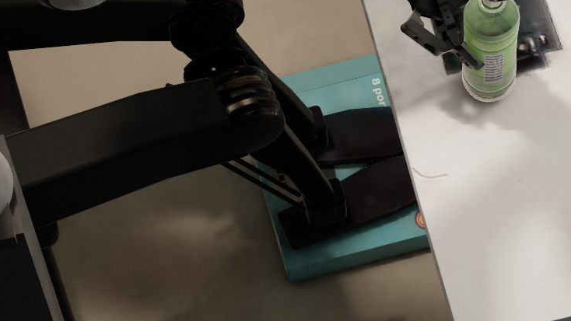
The green bottle at pixel [488, 20] and the spot at pixel [254, 223] differ in depth, and the closer of them is the green bottle at pixel [488, 20].
The spot at pixel [169, 24] and the spot at pixel [496, 290] differ in depth, and the closer of them is the spot at pixel [496, 290].
The spot at pixel [484, 50] and the spot at pixel [78, 276] differ in depth, and the closer of them is the spot at pixel [484, 50].
Along the camera's viewing axis, the spot at pixel [127, 136] is 3.36 metres out.
The direct distance between the green bottle at pixel [488, 20] and the spot at pixel [169, 24] works out to 0.67 metres.
In camera coordinates, the spot at pixel [245, 298] has a depth of 3.85 metres.
The direct distance between the spot at pixel [127, 136] and the spot at pixel [254, 223] works out to 0.58 metres.
